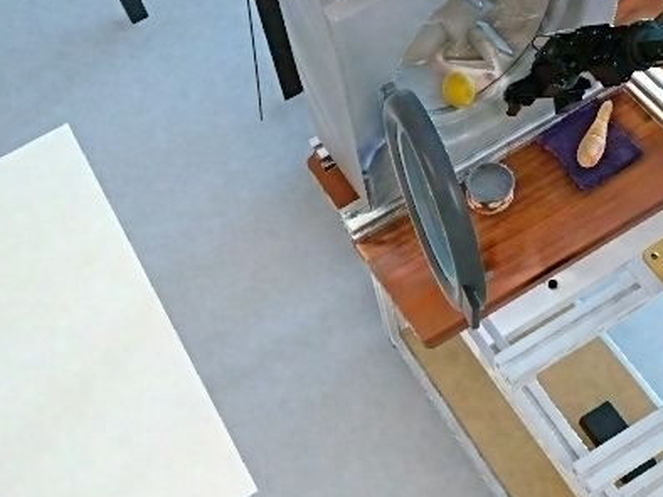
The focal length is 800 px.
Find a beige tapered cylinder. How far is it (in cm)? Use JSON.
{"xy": [589, 154], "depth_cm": 105.7}
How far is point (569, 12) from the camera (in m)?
0.984
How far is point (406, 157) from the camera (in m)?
0.908
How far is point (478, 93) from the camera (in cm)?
106.0
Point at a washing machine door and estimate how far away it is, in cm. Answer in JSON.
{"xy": [409, 159], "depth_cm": 91.1}
